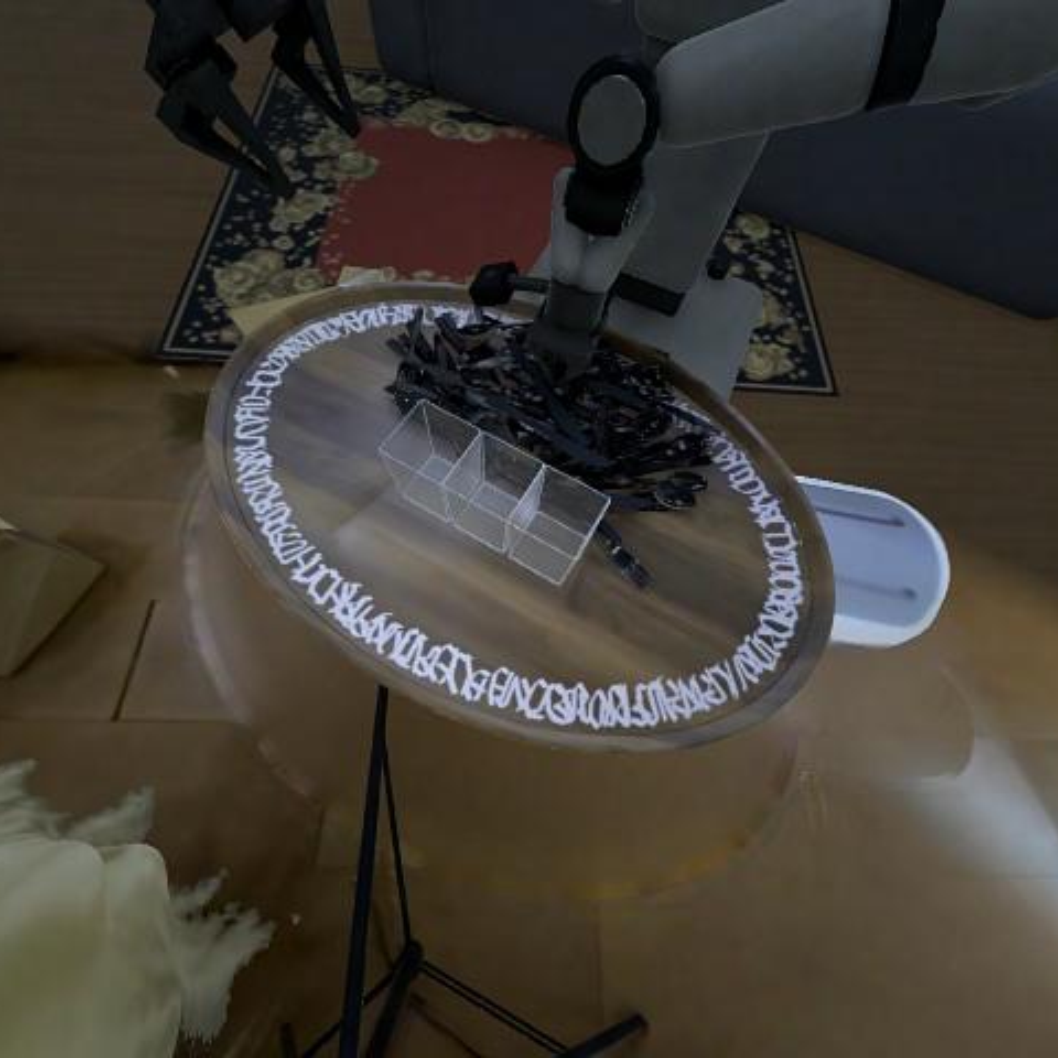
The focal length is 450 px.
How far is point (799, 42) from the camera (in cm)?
25.8
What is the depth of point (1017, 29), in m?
0.226
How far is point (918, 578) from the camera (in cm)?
59.3
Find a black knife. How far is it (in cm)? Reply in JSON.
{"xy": [585, 455], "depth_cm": 52.2}
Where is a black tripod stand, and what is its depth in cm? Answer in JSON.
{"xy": [366, 851], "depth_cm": 49.9}
